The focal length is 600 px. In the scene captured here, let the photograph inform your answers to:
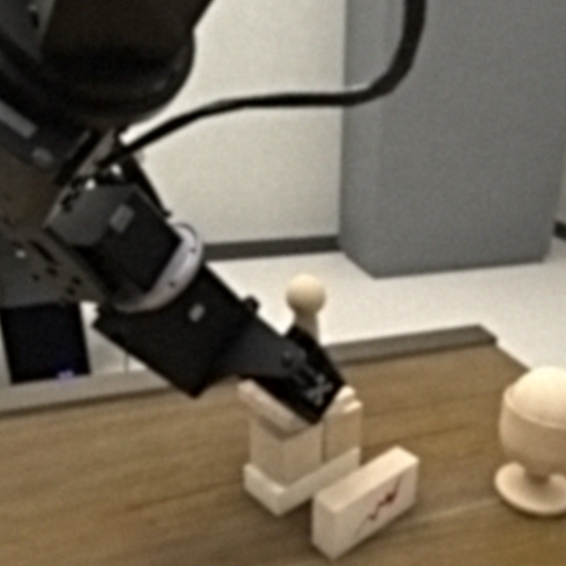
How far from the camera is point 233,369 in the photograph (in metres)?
0.26

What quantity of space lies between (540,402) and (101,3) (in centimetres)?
25.7

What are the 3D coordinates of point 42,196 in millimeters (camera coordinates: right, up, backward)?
(-54, 19, -147)

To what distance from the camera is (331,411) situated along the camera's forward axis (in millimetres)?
305

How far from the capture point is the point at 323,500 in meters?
0.28

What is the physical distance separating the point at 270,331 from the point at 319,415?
2.38 inches

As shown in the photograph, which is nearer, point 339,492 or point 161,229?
point 161,229

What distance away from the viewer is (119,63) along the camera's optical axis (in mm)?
134

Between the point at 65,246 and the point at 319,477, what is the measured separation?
0.19 m

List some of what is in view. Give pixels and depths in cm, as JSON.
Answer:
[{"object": "wooden block", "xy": [336, 530], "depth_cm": 27.5}, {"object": "cream ovoid", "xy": [540, 394], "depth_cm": 28.6}, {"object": "flat white block", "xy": [270, 494], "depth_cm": 31.1}, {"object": "wooden cup", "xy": [543, 460], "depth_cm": 28.6}]

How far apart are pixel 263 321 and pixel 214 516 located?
119 mm

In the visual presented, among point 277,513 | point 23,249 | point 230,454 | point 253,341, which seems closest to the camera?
point 23,249

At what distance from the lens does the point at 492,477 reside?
33.3 centimetres

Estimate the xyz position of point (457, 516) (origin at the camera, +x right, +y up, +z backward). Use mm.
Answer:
(93, -125, -304)

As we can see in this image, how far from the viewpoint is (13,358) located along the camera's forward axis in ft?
4.18

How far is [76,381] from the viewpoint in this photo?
0.44 metres

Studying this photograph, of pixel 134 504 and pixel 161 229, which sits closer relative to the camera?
pixel 161 229

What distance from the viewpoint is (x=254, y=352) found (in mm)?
254
